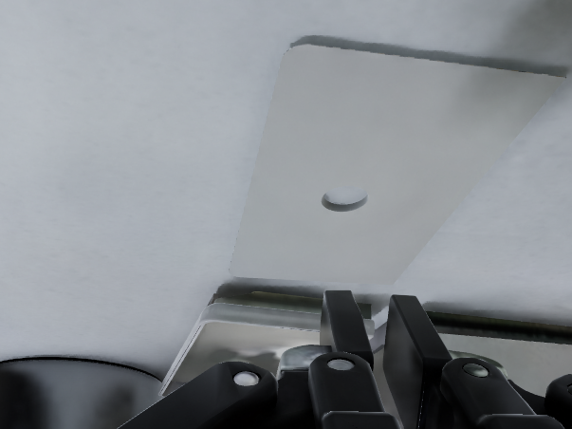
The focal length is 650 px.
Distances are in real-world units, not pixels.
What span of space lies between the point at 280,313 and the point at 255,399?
24.3cm

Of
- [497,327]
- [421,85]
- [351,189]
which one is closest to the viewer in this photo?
[421,85]

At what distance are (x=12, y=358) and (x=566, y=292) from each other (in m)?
0.379

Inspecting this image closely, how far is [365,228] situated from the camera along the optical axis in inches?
11.44

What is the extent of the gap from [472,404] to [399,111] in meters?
0.126

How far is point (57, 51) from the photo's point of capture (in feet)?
0.643

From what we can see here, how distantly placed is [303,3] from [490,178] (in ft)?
0.397

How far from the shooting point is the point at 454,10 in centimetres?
18.2

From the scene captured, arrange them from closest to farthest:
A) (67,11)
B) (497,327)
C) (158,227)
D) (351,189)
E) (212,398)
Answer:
(212,398), (67,11), (351,189), (158,227), (497,327)

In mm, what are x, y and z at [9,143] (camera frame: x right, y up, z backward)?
(-100, 26, -238)

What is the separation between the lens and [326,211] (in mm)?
276

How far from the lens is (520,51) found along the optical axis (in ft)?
0.645

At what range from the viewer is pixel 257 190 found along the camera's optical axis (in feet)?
0.856

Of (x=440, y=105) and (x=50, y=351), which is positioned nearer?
(x=440, y=105)

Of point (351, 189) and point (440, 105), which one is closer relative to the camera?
point (440, 105)

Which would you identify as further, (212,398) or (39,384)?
(39,384)

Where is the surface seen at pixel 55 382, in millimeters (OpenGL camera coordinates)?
(-162, -118, -460)

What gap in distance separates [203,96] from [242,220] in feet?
0.265

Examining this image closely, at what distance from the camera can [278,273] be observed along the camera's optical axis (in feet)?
1.098

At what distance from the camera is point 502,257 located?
0.328 m

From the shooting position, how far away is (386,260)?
321 millimetres

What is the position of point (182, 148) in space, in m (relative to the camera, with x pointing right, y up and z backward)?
(-0.038, 0.024, -0.241)

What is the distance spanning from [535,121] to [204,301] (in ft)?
0.717
